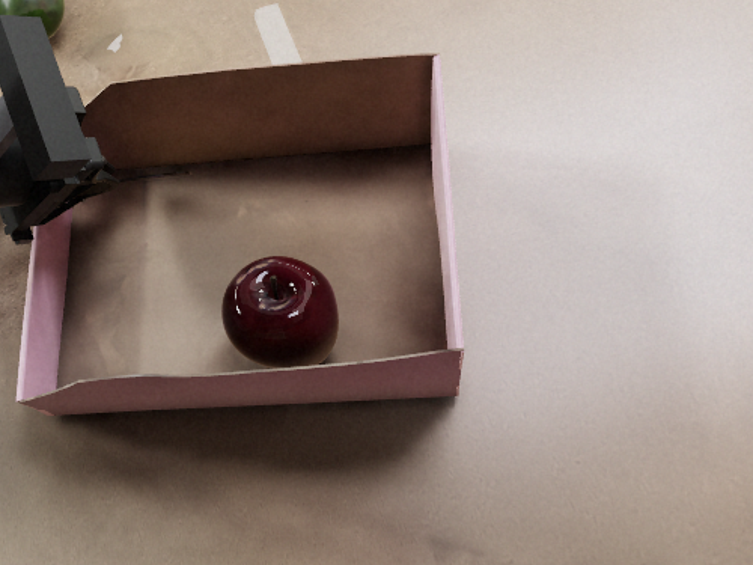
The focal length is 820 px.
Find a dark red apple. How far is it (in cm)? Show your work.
Pixel: (300, 326)
Edges: (221, 312), (338, 312)
Apparent span = 338 - 221 = 117 px
Actual span ~ 7.9 cm
Distance from the camera = focal length * actual span / apparent span = 820 * 7.9 / 117 = 55.4 cm
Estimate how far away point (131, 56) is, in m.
0.72
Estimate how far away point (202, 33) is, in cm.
72.3
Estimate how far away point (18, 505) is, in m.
0.60
